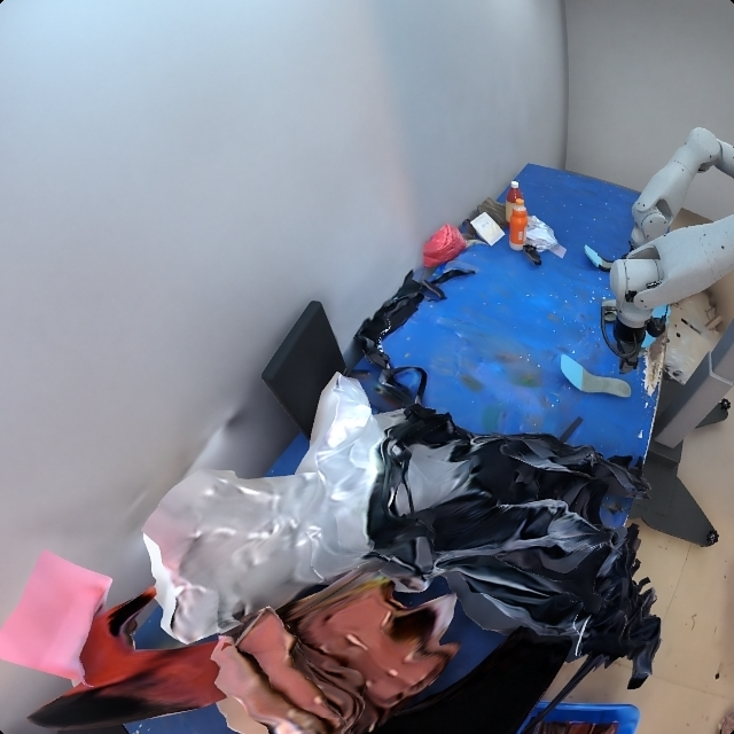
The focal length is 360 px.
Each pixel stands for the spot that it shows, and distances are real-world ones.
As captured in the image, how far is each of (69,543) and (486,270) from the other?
1.470 metres

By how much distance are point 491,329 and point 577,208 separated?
3.059ft

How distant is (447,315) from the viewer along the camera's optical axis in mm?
1114

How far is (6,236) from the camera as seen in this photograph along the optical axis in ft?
0.943

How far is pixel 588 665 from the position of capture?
0.396m

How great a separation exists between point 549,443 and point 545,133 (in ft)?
7.890

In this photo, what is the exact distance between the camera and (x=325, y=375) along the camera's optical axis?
0.916 m

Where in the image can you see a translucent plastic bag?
[353, 449]

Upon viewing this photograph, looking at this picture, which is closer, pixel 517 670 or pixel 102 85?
pixel 102 85

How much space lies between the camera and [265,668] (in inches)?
15.07

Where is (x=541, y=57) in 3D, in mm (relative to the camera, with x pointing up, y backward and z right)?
(1992, -1479, 1127)

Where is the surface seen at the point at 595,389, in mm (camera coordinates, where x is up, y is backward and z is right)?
(-61, -833, 624)

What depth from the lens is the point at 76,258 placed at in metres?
0.396

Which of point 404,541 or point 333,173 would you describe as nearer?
point 404,541

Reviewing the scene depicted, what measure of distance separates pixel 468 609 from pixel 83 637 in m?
0.716

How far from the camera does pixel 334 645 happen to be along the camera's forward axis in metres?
0.504

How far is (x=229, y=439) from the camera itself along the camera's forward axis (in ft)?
2.689

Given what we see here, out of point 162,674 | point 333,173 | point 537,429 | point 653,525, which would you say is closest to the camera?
point 162,674
